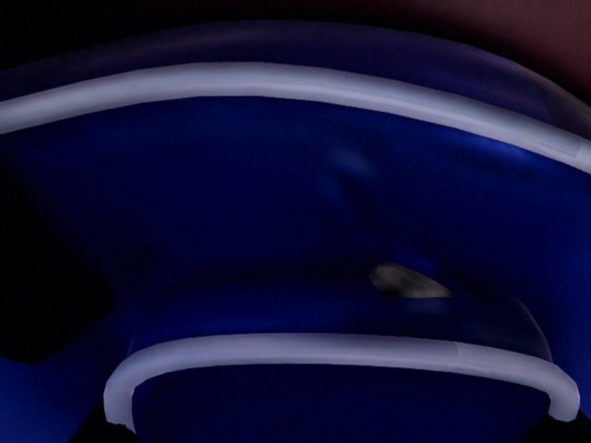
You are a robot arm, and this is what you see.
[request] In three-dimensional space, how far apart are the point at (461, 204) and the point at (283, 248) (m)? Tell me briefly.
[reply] The distance of the point at (461, 204) from the point at (283, 248) is about 0.027 m.
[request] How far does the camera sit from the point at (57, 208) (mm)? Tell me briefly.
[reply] The range from the camera to the point at (57, 208) is 85 mm.
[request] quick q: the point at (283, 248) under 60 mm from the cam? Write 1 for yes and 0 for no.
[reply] 0
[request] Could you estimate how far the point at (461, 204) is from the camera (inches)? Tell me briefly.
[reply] In camera coordinates, the point at (461, 204) has a depth of 3.3 in.
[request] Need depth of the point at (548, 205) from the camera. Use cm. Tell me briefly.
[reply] The range from the camera to the point at (548, 205) is 8.4 cm.
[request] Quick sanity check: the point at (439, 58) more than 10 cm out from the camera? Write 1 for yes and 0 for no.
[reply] 0
